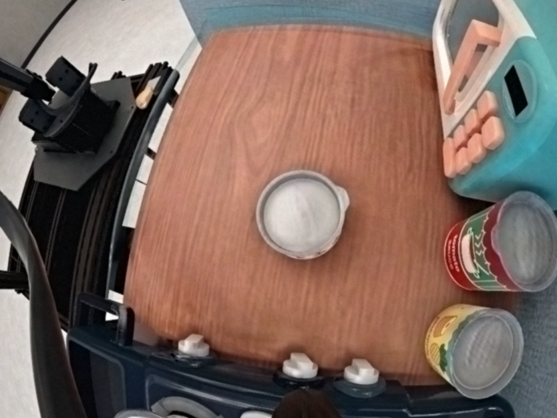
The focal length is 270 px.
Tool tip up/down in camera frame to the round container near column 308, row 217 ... Up.
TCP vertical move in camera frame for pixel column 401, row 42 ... Up.
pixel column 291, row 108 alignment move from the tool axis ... 1 cm to the left; 24 cm up.
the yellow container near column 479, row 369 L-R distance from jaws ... 13 cm to the right.
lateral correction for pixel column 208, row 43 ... 13 cm to the left.
